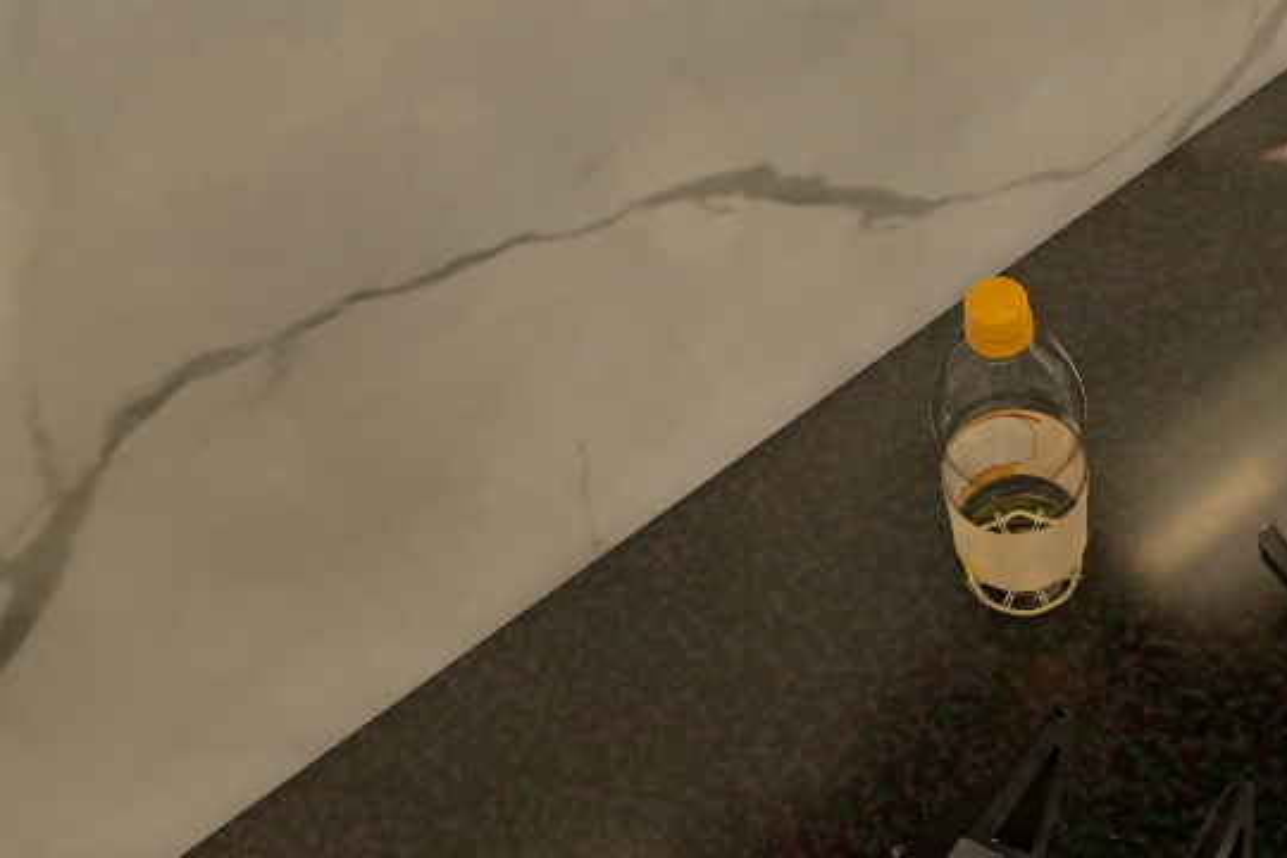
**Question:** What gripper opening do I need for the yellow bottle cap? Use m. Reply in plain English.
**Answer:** In reality, the yellow bottle cap is 0.028 meters wide.

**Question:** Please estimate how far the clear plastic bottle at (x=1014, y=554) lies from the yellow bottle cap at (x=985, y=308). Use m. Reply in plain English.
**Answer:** The distance separating the clear plastic bottle at (x=1014, y=554) and the yellow bottle cap at (x=985, y=308) is roughly 0.185 meters.

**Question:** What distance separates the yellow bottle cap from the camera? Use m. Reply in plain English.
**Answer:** The yellow bottle cap sits 0.587 meters from the camera.

